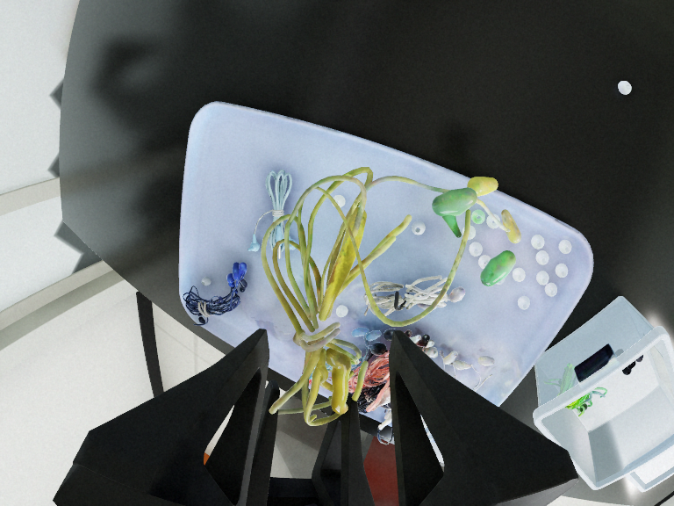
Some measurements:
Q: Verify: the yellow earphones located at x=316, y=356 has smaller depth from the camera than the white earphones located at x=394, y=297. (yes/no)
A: yes
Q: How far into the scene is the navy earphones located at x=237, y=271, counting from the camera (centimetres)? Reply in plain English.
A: Approximately 29.9 cm.
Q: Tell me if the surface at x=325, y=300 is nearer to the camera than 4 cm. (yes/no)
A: no
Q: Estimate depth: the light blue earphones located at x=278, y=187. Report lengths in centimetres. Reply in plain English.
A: The camera is 26.0 cm from the light blue earphones located at x=278, y=187.
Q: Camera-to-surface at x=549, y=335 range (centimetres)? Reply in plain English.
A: About 21.2 cm.
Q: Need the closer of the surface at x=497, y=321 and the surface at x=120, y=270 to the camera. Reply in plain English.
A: That would be the surface at x=497, y=321.
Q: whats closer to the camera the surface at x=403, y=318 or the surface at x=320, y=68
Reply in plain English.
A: Going with the surface at x=320, y=68.
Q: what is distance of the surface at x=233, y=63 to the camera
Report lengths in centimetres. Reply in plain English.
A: About 24.4 cm.
